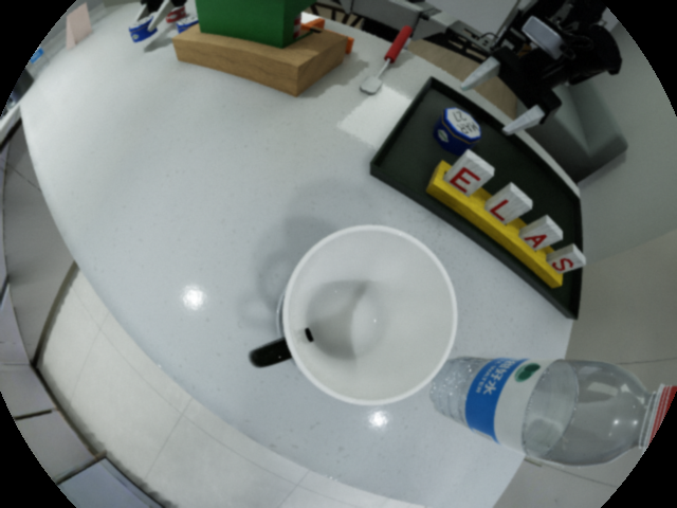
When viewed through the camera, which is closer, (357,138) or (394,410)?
(394,410)

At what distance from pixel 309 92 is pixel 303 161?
0.393 ft

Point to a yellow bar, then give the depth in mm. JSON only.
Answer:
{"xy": [502, 234], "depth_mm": 237}

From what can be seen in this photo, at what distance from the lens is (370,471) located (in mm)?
169

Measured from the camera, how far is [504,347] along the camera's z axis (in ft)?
0.732

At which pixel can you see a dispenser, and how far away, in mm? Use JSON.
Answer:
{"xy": [296, 62], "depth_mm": 228}

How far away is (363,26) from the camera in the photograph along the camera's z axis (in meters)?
0.539

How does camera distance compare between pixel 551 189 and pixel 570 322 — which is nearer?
pixel 570 322

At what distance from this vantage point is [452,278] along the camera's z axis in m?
0.235

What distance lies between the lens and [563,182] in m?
0.309

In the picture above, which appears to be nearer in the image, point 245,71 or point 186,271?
point 186,271

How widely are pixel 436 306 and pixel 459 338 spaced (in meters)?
0.116

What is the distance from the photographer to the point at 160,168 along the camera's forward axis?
219mm

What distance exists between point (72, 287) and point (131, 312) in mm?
1435

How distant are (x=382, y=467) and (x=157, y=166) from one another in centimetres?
38.6

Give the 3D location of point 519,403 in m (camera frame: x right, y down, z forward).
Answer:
(0.099, 0.082, 0.095)

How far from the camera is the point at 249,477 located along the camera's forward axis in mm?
754

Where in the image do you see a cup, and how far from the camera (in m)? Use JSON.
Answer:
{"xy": [379, 293], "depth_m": 0.197}

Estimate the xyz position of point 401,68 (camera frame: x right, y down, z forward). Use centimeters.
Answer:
(10.6, -31.3, 33.5)

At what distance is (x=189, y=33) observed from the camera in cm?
23.5

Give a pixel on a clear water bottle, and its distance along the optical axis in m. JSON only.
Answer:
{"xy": [498, 403], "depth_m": 0.110}
